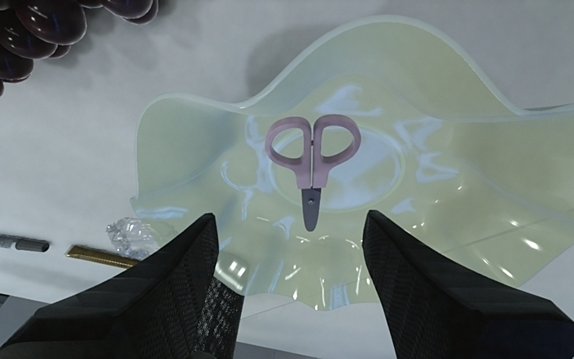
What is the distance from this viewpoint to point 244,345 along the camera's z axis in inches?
53.93

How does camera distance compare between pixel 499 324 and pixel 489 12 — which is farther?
pixel 489 12

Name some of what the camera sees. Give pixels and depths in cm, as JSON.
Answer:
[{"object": "grey tube", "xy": [5, 240], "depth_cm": 32.2}]

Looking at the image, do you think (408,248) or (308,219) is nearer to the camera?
(408,248)

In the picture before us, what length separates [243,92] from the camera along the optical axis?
0.456 feet

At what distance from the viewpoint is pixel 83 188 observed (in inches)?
8.96

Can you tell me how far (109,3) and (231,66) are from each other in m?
0.056

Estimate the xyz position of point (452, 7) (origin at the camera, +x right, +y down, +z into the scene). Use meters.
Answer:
(0.065, -0.068, 0.101)

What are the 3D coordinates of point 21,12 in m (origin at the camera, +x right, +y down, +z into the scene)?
(-0.081, -0.051, 0.078)

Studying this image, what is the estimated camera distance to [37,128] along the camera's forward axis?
176mm

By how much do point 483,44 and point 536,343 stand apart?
0.369 ft

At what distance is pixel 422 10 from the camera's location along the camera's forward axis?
103 millimetres

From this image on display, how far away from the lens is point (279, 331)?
2.083 ft

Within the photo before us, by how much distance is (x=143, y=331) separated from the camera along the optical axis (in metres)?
0.061

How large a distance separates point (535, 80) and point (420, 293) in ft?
0.392

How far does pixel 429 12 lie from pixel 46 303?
5.036ft

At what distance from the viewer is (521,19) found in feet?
0.334

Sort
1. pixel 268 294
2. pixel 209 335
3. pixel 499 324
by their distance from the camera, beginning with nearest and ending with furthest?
pixel 499 324 < pixel 209 335 < pixel 268 294
